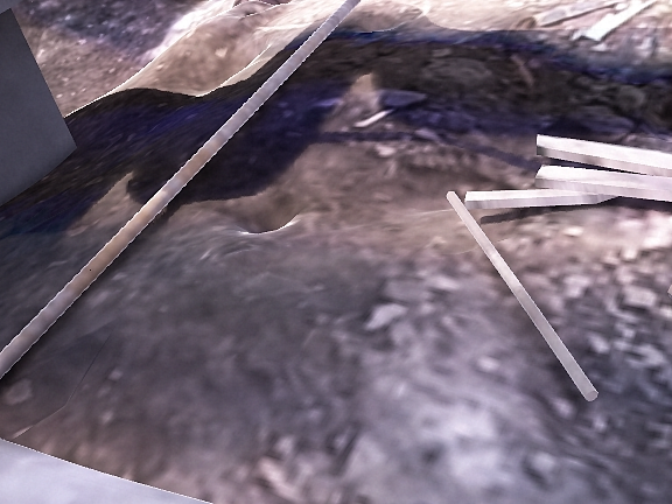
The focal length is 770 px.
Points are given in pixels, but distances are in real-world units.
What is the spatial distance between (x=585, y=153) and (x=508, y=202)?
48mm

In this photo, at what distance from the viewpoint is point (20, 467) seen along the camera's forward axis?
0.468 ft

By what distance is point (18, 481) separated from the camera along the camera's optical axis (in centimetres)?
14.0

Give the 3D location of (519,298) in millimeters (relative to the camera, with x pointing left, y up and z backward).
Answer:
(-73, -18, -303)

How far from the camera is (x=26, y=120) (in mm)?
558

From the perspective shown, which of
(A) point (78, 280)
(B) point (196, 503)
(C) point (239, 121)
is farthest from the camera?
(C) point (239, 121)

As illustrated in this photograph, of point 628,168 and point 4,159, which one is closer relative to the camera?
point 628,168

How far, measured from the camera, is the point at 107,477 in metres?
0.138

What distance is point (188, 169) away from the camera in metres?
0.439

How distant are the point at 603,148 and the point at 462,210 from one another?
7.7cm

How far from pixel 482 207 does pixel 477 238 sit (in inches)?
1.01

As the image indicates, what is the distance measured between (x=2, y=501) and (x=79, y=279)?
26.0 centimetres

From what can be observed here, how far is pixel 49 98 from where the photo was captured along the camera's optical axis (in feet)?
1.876

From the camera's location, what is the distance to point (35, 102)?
1.844 ft

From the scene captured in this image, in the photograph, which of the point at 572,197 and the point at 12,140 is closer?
the point at 572,197

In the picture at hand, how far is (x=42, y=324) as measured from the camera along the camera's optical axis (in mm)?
369

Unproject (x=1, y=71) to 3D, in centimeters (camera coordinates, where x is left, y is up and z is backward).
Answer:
(22.6, 12.2, -53.5)
